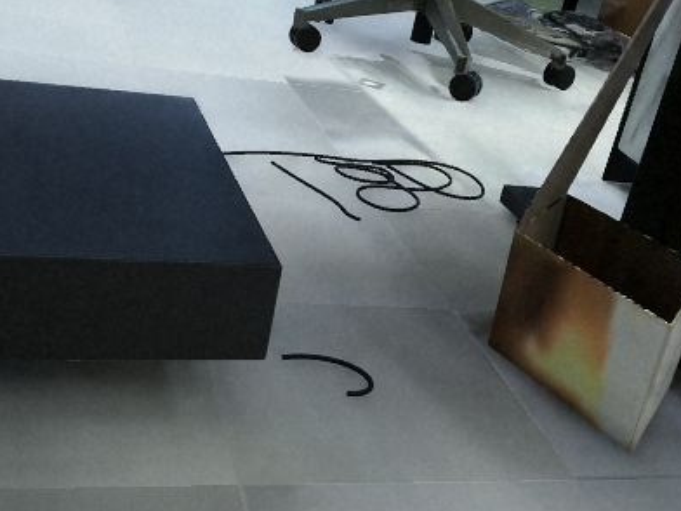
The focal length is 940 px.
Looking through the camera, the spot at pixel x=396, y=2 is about 218.1 cm away.
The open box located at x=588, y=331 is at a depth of 89.9 cm.
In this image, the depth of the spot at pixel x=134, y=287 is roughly 71.6 cm.
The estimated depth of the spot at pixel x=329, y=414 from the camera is 84.0 cm.
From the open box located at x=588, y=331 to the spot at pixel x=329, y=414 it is 26.2 cm.
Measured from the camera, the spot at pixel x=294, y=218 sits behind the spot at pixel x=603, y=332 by 35.2 cm.
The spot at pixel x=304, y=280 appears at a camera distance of 107.5 cm.
